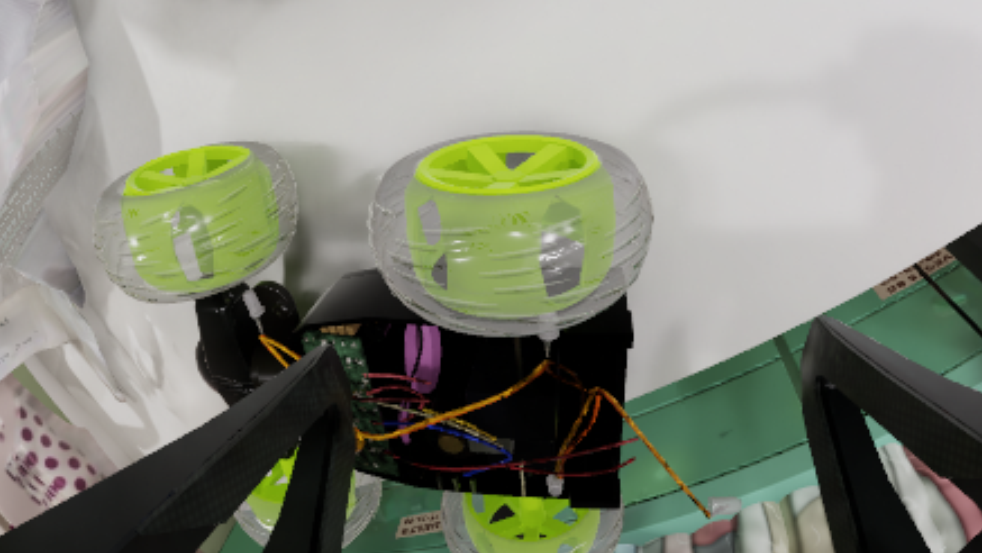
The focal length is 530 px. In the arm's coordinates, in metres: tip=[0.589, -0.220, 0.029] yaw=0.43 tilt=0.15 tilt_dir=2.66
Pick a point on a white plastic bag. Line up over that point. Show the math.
White plastic bag: pixel (16, 93)
Going straight down, the gripper lands at: (576, 322)
Gap right in the picture ≈ -0.206 m
Gap up in the picture ≈ 0.070 m
Picture right, in the arm's axes = (cos(yaw), sin(yaw)) = (cos(0.43), sin(0.43)) = (0.909, 0.417)
Picture up, in the arm's axes = (-sin(yaw), cos(yaw)) = (-0.417, 0.909)
Move = gap right · picture right + gap up · picture up = -0.206 · (0.909, 0.417) + 0.070 · (-0.417, 0.909) = (-0.216, -0.022) m
Goal = tip + move = (0.589, -0.220) + (-0.216, -0.022) = (0.373, -0.242) m
Length of the move = √((-0.216)² + (-0.022)²) = 0.217 m
Already lined up (within 0.02 m)? 0.217 ≥ 0.02, so no
